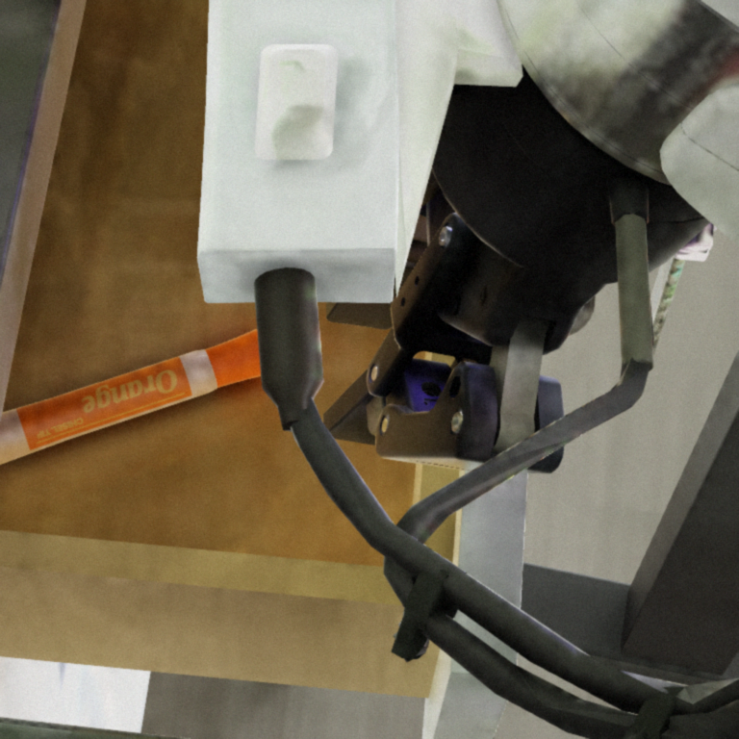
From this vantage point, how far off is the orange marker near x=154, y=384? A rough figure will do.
Approx. 67 cm

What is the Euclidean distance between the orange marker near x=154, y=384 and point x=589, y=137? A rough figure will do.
Approx. 34 cm

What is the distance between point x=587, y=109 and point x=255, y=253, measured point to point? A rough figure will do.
Approx. 8 cm

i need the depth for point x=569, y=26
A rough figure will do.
Approx. 34 cm

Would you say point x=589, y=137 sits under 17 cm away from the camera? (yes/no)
No

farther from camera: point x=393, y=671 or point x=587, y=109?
Point x=393, y=671

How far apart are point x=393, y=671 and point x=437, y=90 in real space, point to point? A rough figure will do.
Approx. 32 cm

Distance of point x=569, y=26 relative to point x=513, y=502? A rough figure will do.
Approx. 23 cm

